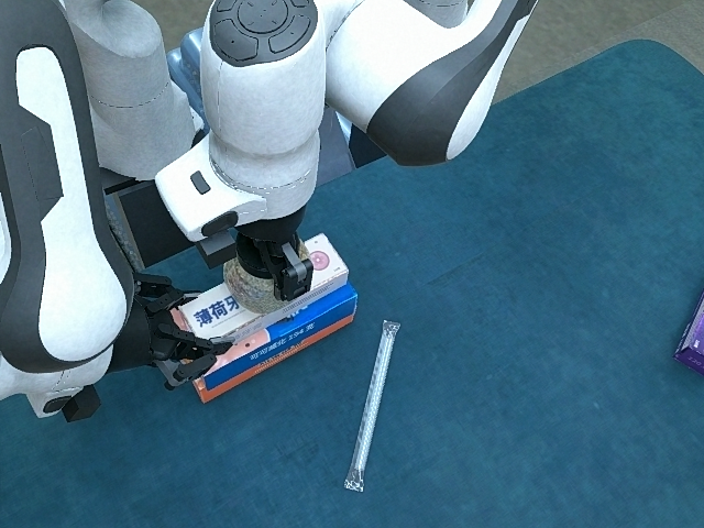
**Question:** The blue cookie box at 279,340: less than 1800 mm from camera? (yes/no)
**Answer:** yes

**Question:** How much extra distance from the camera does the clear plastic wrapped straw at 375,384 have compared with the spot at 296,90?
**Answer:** roughly 426 mm

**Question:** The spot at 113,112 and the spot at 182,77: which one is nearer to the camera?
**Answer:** the spot at 113,112

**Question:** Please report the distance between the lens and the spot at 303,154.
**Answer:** roughly 495 mm

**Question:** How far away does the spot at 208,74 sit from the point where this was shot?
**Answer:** roughly 425 mm

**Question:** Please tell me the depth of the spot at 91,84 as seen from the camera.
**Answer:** roughly 825 mm

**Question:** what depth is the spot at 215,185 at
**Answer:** roughly 515 mm

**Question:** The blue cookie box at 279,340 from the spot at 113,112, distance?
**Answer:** roughly 377 mm

